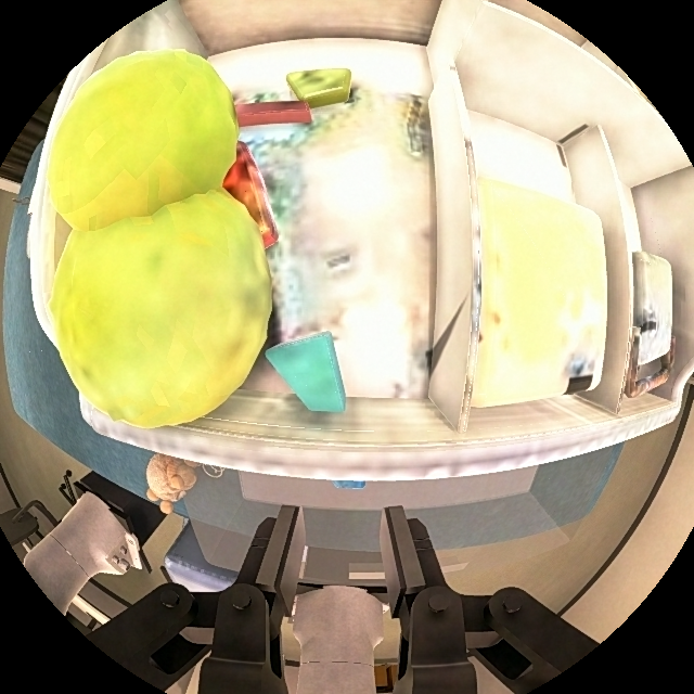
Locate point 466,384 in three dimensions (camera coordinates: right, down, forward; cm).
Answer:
(2.3, 0.7, 4.8)

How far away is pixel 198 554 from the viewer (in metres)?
0.35

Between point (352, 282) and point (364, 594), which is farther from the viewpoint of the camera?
point (364, 594)

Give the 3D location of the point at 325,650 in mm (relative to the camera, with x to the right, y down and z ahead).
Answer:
(-29, 422, 200)

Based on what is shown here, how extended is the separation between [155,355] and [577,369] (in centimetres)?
8.7

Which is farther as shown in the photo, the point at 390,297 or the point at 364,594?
the point at 364,594

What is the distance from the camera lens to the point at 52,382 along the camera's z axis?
10.86 inches

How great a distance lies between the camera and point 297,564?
0.07 metres

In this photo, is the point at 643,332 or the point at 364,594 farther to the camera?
the point at 364,594

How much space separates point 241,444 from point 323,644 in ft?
1.43

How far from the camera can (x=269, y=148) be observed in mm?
62

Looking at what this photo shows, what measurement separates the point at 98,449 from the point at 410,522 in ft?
1.65

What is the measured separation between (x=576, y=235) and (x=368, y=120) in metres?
0.07

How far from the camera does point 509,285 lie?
0.157 ft

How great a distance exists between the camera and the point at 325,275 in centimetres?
6.7

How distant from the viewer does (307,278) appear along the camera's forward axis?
67 millimetres

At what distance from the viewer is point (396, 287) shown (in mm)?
67

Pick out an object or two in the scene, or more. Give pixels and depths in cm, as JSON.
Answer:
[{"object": "teal green eraser", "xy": [299, 360], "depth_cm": 5.6}, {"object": "yellow round toy", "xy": [138, 201], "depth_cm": 2.5}, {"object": "small yellow-green block", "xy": [334, 82], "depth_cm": 5.3}]
